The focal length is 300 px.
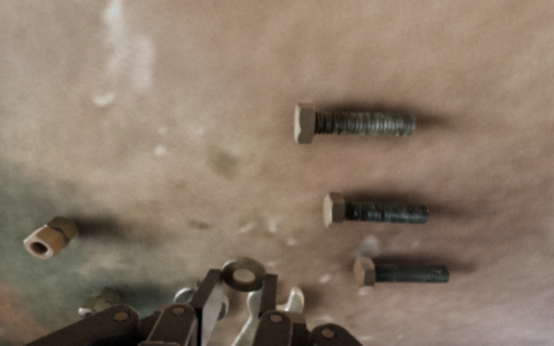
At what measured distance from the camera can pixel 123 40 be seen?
11.7 cm

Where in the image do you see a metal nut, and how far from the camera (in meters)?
(114,295), 0.184 meters

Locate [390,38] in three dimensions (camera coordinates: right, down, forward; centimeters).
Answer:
(4.1, -4.9, 11.0)

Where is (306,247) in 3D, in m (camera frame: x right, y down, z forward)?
(0.016, 0.040, 0.160)

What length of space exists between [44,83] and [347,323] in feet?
0.670

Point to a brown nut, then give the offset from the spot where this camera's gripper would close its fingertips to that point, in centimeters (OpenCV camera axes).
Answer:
(45, 242), offset (-9.7, -2.5, -0.5)

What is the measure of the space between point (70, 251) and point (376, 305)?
18.2 cm

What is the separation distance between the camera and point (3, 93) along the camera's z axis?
131 mm

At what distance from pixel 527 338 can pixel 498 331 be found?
0.064 ft

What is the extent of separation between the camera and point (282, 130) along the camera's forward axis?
130 millimetres

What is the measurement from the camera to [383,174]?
136 mm

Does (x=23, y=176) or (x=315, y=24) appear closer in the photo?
(x=315, y=24)

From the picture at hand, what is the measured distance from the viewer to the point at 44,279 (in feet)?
0.618

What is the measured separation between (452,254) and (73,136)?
0.196 metres

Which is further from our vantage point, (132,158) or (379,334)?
(379,334)

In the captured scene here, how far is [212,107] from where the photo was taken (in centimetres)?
12.7

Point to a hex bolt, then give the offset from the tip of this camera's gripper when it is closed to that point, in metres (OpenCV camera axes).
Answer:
(332, 201), offset (0.041, -0.048, -0.024)

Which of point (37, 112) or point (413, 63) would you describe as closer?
point (413, 63)

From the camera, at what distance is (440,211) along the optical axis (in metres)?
0.143

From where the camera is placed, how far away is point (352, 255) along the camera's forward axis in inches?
6.32
